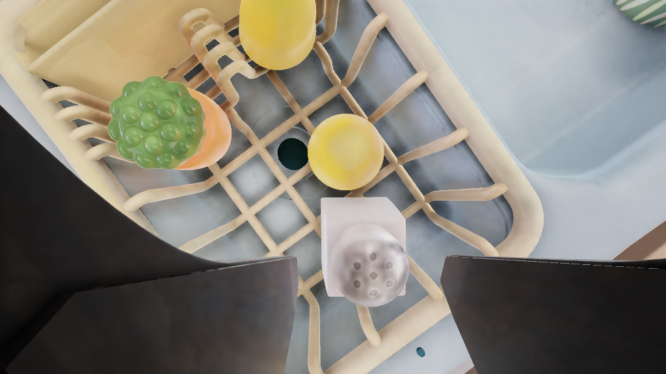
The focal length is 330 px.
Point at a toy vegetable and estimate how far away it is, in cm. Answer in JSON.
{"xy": [140, 123], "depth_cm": 10.9}
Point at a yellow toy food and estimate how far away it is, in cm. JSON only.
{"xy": [339, 154], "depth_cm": 13.2}
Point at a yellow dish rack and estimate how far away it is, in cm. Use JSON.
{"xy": [137, 43], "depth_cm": 13.2}
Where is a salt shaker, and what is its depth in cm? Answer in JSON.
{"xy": [354, 252], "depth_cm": 9.8}
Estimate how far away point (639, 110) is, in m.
0.15
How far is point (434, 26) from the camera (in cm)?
17.6
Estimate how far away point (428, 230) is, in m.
0.18
